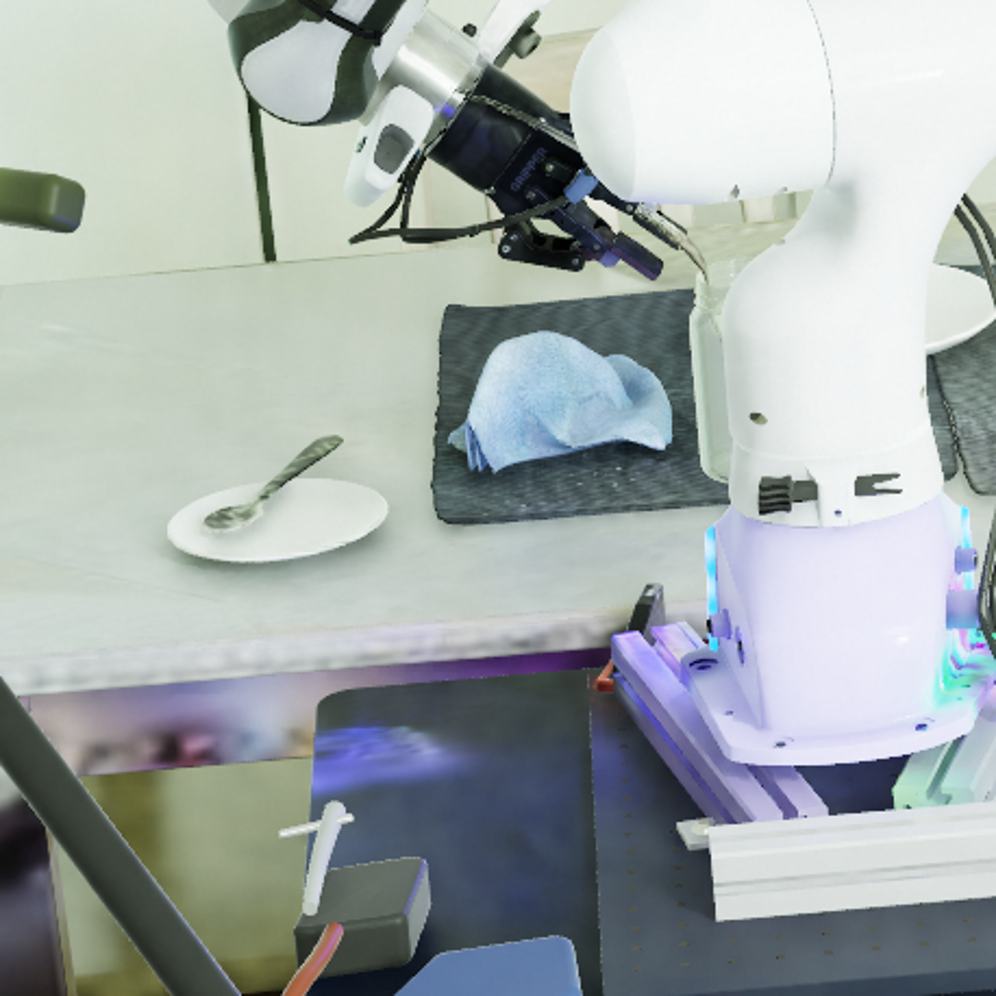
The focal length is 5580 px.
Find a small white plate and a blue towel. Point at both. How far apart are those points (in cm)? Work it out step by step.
Small white plate: pixel (303, 523), depth ≈ 352.9 cm
Blue towel: pixel (583, 390), depth ≈ 362.9 cm
Difference in the image plane ≈ 19.7 cm
Depth difference = 362.9 − 352.9 = 10.0 cm
Straight-line distance = √(difference in the image plane² + depth difference²) = √(19.7² + 10.0²) = 22.1 cm
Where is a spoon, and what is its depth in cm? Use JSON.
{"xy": [218, 520], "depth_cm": 353.2}
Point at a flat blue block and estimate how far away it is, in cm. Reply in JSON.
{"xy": [459, 990], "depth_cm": 287.9}
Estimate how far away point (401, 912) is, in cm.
295.8
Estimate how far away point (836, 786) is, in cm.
311.1
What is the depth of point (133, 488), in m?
3.631
